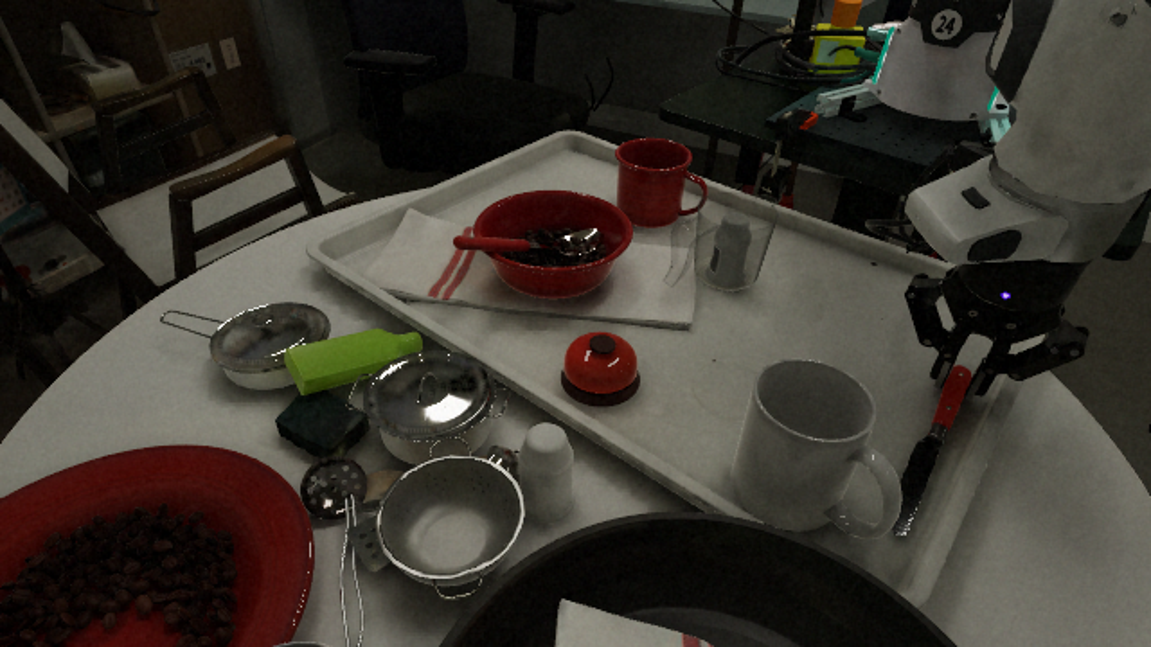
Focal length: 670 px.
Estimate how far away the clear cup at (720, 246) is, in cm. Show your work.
True span ≈ 10.9 cm
Edge pixels: (716, 290), (727, 190)
Span in the image = sqrt((727 - 716)^2 + (290 - 190)^2) = 101 px
Depth = focal length * true span / span in the image = 670 * 10.9 / 101 = 72.3 cm
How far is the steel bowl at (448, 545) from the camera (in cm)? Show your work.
True span ≈ 9.7 cm
Edge pixels: (407, 574), (492, 462)
Span in the image = sqrt((492 - 407)^2 + (574 - 462)^2) = 141 px
Depth = focal length * true span / span in the image = 670 * 9.7 / 141 = 46.1 cm
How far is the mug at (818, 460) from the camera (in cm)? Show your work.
True span ≈ 11.8 cm
Edge pixels: (811, 529), (829, 364)
Span in the image = sqrt((829 - 811)^2 + (529 - 364)^2) = 166 px
Depth = focal length * true span / span in the image = 670 * 11.8 / 166 = 47.6 cm
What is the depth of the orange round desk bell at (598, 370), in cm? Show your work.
True span ≈ 6.6 cm
Edge pixels: (561, 370), (638, 370)
Span in the image = 638 - 561 = 77 px
Depth = focal length * true span / span in the image = 670 * 6.6 / 77 = 57.4 cm
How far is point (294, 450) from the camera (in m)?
0.54
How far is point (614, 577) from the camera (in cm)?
43.1
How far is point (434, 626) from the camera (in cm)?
42.6
